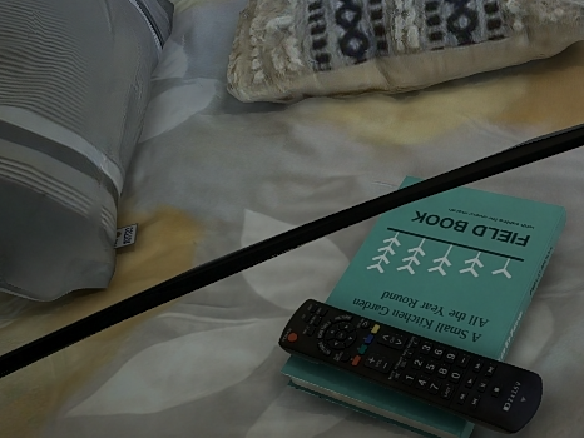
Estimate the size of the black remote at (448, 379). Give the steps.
Actual size ~ 21.3 cm
Edge pixels: (285, 326), (537, 409)
Size in pixels = sqrt((537 - 285)**2 + (409 - 326)**2) = 265 px
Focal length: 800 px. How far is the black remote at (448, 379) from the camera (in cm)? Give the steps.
Distance = focal length * actual size / size in pixels = 800 * 21.3 / 265 = 64.3 cm
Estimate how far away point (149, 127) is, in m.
1.062
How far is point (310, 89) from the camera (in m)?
1.030
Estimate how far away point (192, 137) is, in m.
1.006
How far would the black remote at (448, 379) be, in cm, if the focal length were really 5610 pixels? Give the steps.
Distance = focal length * actual size / size in pixels = 5610 * 21.3 / 265 = 450.9 cm
